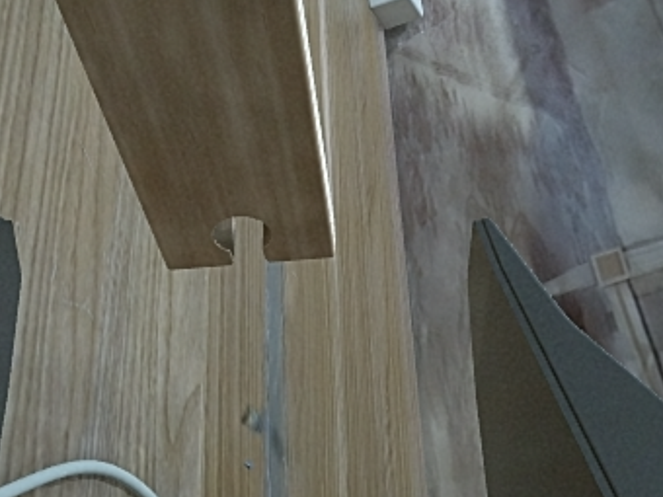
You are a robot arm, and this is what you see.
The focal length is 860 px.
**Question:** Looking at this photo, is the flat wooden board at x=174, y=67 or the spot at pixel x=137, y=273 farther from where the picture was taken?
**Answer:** The spot at pixel x=137, y=273

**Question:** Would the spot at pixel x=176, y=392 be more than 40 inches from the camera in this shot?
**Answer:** No

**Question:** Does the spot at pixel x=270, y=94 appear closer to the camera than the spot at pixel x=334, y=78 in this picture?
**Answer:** Yes

